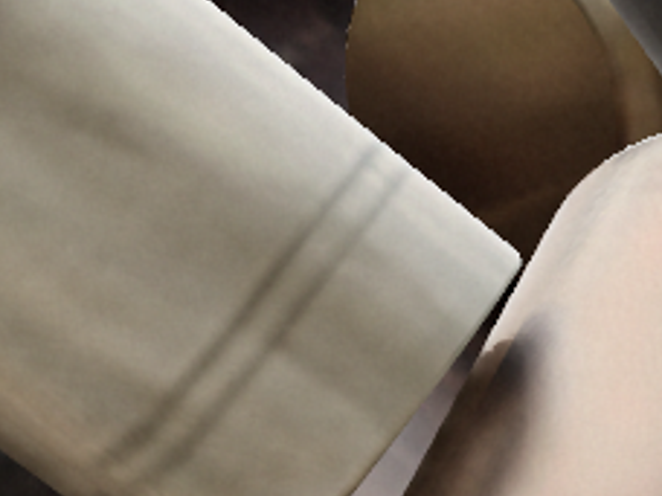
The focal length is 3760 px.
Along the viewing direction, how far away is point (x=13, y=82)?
44.8 cm
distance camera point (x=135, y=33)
45.6 cm
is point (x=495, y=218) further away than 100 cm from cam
No
